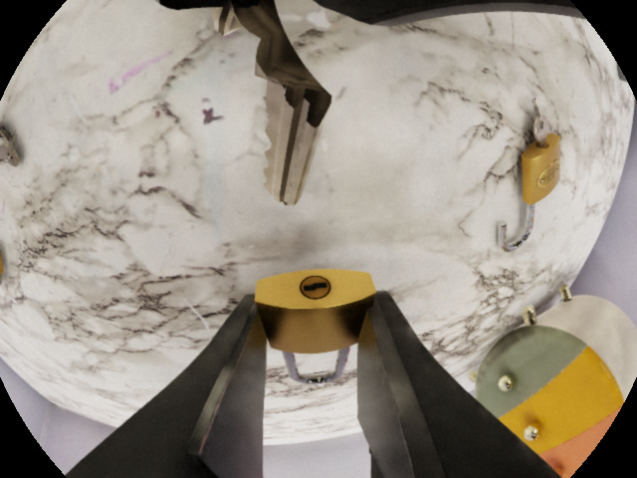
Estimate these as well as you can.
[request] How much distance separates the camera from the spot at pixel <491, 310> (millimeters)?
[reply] About 174 mm from the camera.
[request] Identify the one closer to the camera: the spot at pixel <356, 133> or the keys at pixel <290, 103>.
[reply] Pretty sure it's the keys at pixel <290, 103>.
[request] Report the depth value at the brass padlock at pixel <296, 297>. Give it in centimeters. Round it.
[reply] It's 6 cm away.
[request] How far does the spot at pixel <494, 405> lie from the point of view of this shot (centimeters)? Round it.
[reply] Roughly 21 cm from the viewpoint.
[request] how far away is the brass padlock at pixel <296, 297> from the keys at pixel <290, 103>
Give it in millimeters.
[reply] 47 mm
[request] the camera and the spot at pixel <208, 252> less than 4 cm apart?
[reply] nope
